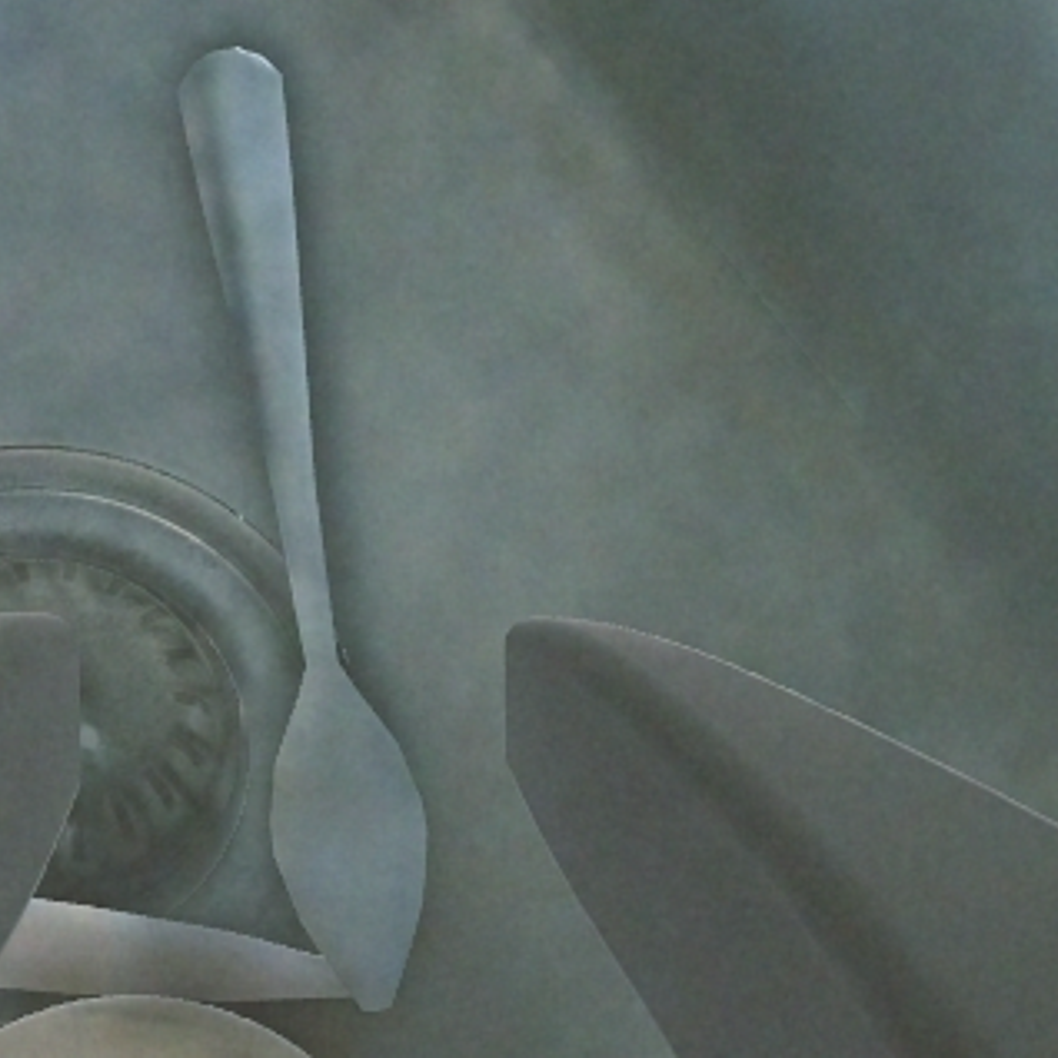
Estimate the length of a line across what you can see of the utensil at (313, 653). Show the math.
Physical span ~ 19.3 cm
Edge pixels: (199, 60), (382, 1008)
Span in pixels = sqrt((382 - 199)**2 + (1008 - 60)**2) = 966 px
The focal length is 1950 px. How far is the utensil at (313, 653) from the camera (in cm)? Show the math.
Distance from the camera = focal length * physical span / span in pixels = 1950 * 19.3 / 966 = 39.0 cm
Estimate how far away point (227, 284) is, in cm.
35.5
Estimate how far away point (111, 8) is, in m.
0.35
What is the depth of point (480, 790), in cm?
38.7
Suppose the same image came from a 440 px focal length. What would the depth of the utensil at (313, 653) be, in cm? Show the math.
Distance from the camera = focal length * physical span / span in pixels = 440 * 19.3 / 966 = 8.8 cm
